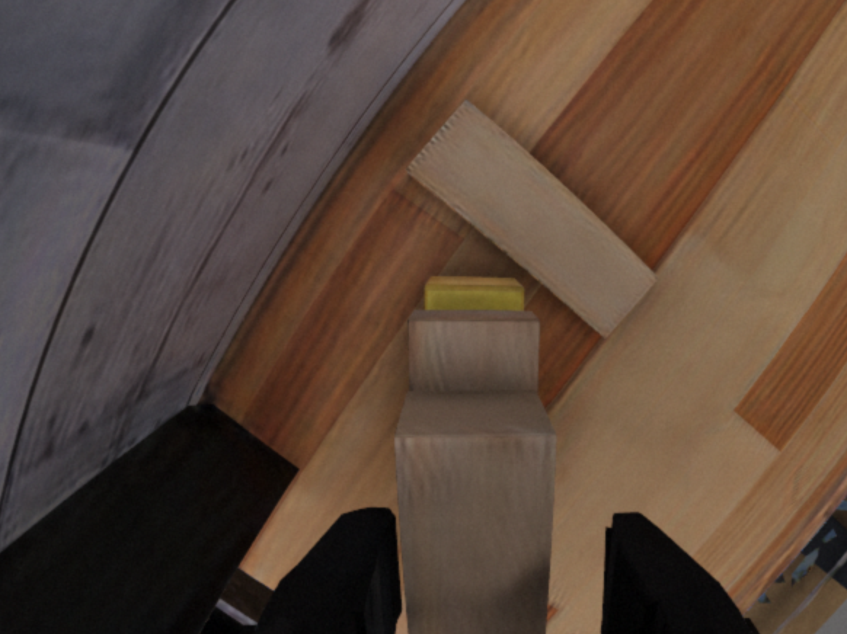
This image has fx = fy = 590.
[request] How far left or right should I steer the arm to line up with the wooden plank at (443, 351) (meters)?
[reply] 0.012 meters left
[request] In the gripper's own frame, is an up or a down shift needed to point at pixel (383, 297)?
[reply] Up
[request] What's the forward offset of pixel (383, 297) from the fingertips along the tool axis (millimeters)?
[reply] 88 millimeters
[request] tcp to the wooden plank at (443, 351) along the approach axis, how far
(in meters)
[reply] 0.015 meters
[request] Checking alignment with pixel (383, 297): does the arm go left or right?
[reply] Left
